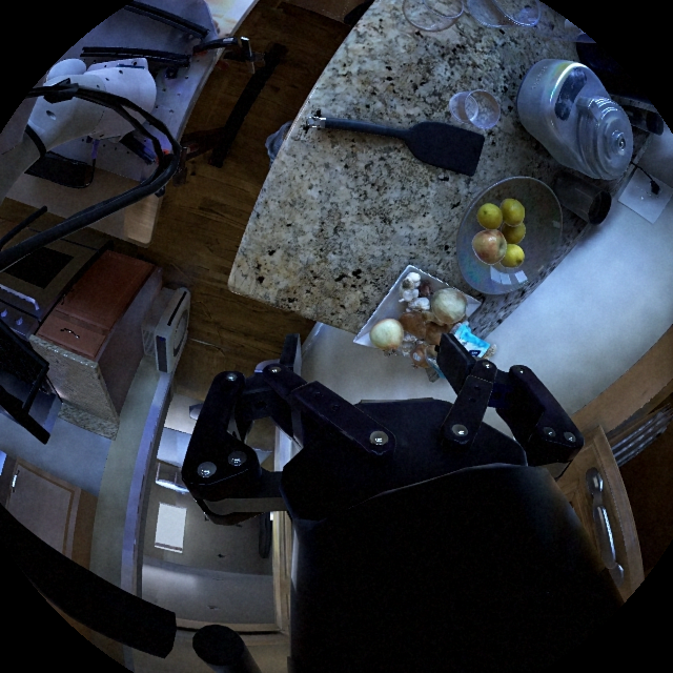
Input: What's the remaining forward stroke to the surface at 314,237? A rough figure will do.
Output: 43 centimeters.
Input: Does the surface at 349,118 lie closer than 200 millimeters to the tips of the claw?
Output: No.
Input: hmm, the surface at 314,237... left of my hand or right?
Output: Left.
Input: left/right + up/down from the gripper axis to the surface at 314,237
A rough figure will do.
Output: Left by 5 centimeters / up by 3 centimeters.
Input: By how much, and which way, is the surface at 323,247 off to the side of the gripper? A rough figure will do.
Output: Left by 3 centimeters.
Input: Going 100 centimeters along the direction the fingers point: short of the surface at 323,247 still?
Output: No.
